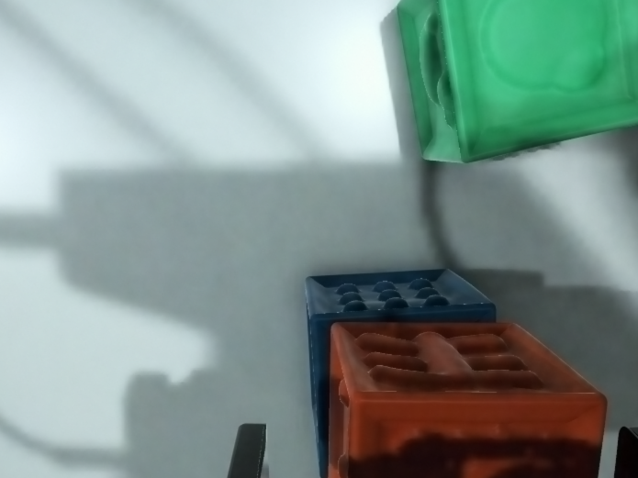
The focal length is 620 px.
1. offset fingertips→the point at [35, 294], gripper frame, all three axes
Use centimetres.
Left 13.4cm, up 2.0cm and forward 7.3cm
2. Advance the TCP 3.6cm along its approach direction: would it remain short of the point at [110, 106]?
Yep
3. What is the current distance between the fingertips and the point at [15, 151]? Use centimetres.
17.1cm
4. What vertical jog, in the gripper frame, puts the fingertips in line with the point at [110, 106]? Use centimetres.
Up 8.9cm
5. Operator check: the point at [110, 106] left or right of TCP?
Left
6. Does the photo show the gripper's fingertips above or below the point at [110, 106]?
Below
